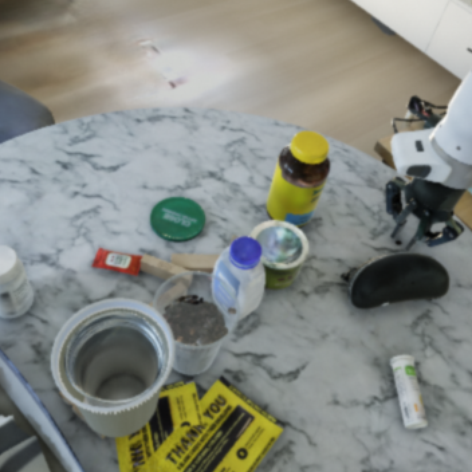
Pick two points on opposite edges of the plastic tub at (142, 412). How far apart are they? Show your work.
Actual size ≈ 13.3 cm
Edge pixels: (87, 422), (134, 300)
Size in pixels = √((134 - 87)² + (422 - 300)²) = 131 px
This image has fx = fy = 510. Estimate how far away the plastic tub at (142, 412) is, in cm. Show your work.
Distance = focal length · actual size / size in pixels = 510 · 13.3 / 131 = 51.8 cm
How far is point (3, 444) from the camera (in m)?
0.524
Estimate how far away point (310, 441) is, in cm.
62.4
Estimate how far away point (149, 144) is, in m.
0.902
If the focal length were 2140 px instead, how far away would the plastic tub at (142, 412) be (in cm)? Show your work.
Distance = focal length · actual size / size in pixels = 2140 · 13.3 / 131 = 217.3 cm
